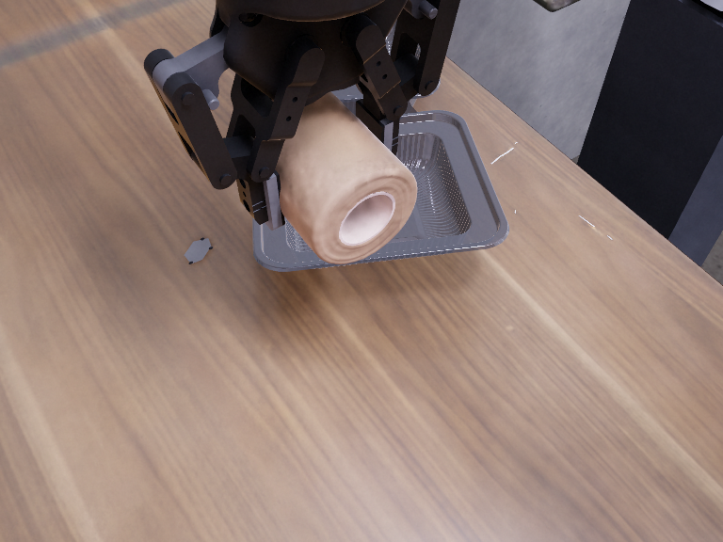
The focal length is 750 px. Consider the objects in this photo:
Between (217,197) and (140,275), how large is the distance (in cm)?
8.0

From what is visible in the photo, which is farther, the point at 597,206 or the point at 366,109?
the point at 597,206

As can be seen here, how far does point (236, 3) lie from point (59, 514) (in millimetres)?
275

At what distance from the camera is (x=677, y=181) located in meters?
0.774

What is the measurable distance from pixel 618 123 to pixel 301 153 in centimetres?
57.0

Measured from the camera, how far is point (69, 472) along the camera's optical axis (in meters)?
0.400

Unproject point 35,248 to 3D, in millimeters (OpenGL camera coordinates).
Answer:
(-213, 14, -492)

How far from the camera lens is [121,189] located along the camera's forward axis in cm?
52.5

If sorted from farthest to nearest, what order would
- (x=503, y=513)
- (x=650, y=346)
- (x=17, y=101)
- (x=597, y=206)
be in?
(x=17, y=101) → (x=597, y=206) → (x=650, y=346) → (x=503, y=513)

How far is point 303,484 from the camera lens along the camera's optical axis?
0.397m

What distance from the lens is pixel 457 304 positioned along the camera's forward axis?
0.469 m

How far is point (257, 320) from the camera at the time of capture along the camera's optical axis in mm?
460

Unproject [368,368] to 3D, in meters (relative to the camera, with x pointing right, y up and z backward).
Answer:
(0.004, -0.057, -0.440)

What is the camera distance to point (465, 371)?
1.443ft

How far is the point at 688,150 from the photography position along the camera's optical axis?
29.29 inches

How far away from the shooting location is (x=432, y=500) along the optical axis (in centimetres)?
39.3

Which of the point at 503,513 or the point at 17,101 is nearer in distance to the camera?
the point at 503,513

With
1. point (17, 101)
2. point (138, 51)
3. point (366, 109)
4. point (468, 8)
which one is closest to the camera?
point (366, 109)

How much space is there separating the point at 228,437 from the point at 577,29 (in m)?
1.272

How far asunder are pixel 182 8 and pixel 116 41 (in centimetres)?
6.8

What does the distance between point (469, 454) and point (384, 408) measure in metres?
0.053

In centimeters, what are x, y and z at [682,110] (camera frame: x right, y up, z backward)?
(31.1, 15.5, -72.7)

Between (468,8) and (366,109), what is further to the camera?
(468,8)
